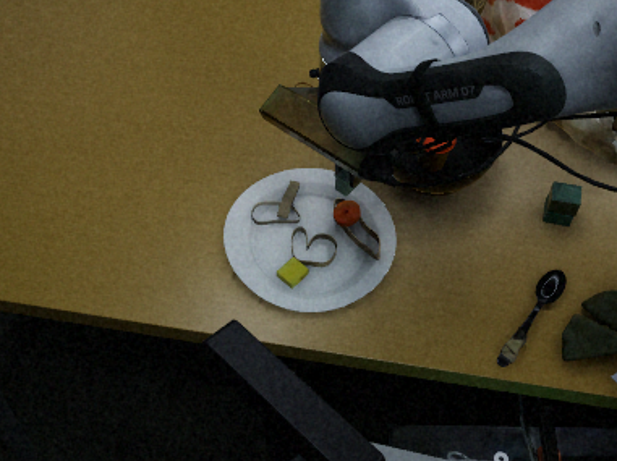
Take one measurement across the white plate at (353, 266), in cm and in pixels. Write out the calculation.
Real size ≈ 22.8 cm
Edge pixels: (223, 240), (396, 240)
Apparent size = 396 − 223 = 173 px
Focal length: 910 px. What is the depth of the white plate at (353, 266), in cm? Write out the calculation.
Depth = focal length × real size / apparent size = 910 × 22.8 / 173 = 119.9 cm
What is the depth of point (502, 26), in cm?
131.7
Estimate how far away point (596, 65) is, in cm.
65.4
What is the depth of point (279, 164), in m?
1.29
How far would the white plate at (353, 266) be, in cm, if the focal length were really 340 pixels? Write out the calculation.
Depth = focal length × real size / apparent size = 340 × 22.8 / 173 = 44.8 cm
